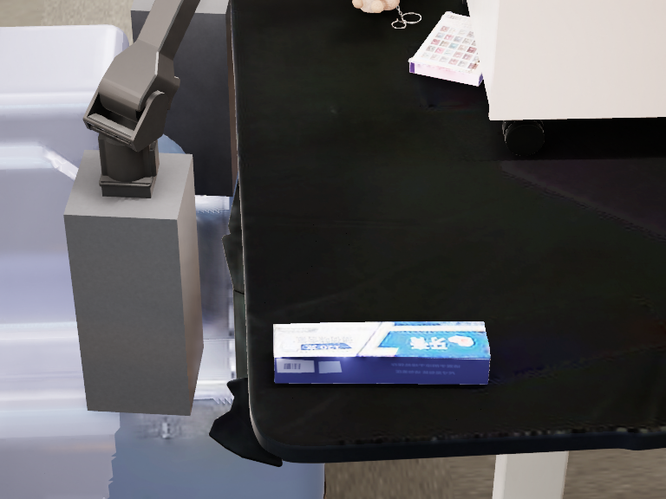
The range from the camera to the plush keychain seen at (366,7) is 7.7 feet.
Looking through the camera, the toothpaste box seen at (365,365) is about 5.7 feet away.
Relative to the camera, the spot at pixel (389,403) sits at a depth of 5.7 feet.
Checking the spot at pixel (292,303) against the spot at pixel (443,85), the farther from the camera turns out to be the spot at pixel (443,85).
